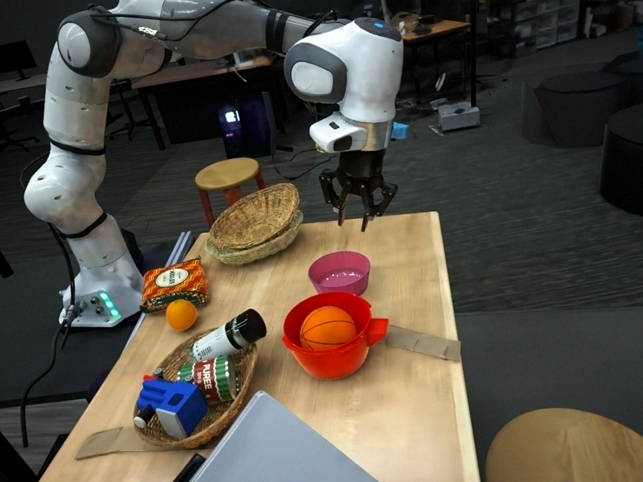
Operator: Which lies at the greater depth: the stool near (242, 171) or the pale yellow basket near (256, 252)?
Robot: stool
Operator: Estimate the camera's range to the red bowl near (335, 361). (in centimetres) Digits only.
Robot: 70.7
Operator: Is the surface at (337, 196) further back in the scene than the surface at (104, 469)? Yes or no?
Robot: yes
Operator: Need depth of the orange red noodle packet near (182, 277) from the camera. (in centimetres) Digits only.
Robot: 100.9
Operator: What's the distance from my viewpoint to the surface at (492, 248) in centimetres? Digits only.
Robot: 269.0
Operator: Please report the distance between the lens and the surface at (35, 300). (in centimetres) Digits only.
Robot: 134.6
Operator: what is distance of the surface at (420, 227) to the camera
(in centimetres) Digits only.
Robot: 109.1
